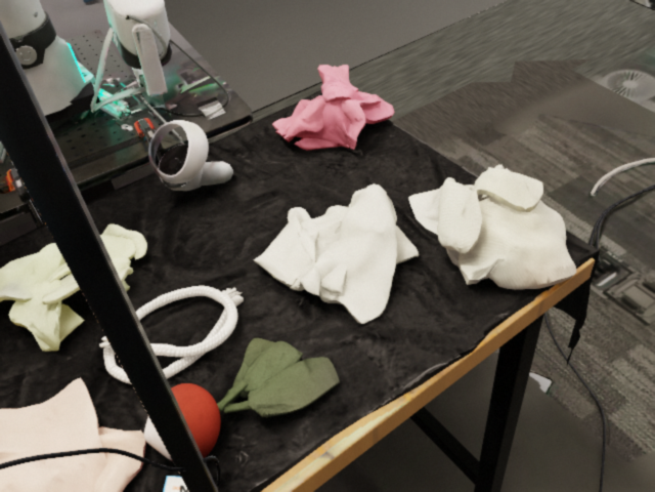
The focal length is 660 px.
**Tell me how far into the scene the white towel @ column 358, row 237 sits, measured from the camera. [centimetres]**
approximately 88.0 centimetres

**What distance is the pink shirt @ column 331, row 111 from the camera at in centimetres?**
approximately 107.2 centimetres

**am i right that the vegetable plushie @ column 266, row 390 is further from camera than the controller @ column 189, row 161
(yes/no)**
no

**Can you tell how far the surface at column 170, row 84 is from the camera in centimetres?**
approximately 131.2 centimetres

